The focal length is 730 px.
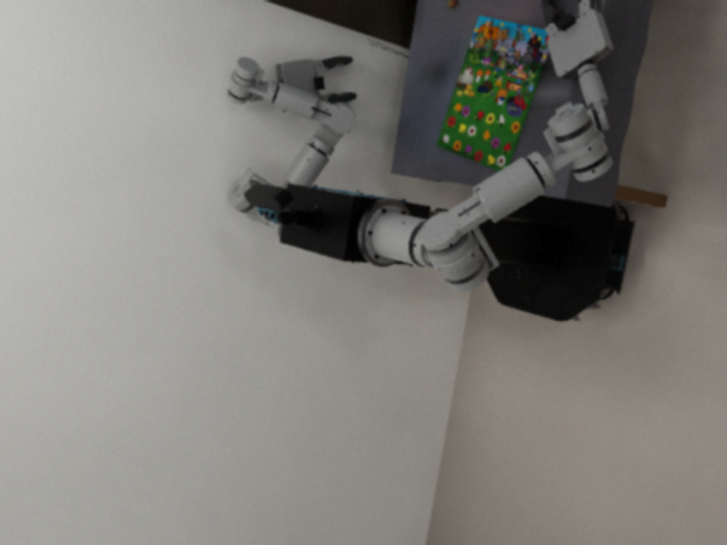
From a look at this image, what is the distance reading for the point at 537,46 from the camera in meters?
2.110

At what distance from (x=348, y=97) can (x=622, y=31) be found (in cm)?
88.0

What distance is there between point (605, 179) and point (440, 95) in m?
0.603

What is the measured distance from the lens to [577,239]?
99.13 inches

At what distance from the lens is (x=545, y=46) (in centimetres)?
208.9

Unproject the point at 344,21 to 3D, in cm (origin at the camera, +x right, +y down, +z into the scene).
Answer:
(-6.5, -84.8, 245.9)

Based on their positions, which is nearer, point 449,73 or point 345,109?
point 345,109

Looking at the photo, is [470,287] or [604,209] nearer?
[470,287]

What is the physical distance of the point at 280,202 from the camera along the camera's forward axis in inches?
68.43

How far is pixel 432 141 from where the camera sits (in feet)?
7.909

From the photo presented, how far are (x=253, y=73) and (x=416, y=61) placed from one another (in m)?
0.648

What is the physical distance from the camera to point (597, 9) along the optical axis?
77.70 inches

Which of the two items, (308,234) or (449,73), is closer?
(308,234)

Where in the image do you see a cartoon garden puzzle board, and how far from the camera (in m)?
[496, 129], 2.212 m

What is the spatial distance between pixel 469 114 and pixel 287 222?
0.803m

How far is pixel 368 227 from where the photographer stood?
5.887 ft

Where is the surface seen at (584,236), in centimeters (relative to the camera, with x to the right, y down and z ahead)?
(75.9, -12.4, 249.8)

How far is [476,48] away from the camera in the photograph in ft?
7.470
